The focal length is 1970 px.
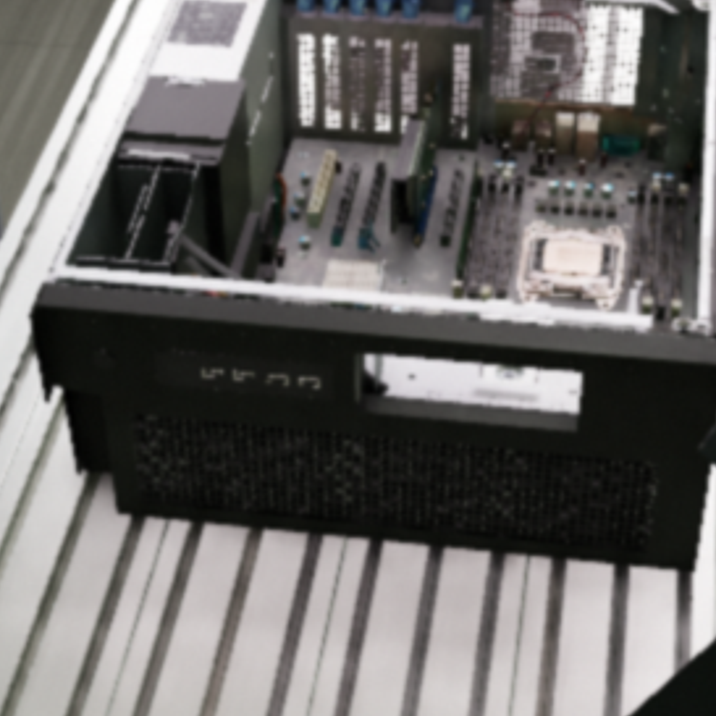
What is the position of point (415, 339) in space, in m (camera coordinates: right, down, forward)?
(0.034, -0.011, 1.172)

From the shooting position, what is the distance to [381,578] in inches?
49.51

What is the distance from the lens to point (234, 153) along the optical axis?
137.6cm

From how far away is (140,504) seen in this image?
1.29 m

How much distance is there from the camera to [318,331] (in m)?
1.18

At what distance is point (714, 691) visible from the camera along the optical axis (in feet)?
3.55

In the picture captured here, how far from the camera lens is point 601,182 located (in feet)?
5.11

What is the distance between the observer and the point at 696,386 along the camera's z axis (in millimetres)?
1163

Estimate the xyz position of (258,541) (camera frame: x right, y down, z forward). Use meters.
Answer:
(-0.066, 0.122, 1.302)

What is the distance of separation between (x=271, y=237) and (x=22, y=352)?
21.0cm

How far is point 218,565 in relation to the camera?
1.27m

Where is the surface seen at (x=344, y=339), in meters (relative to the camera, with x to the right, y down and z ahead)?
(-0.008, -0.011, 1.180)

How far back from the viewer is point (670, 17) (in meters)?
1.51
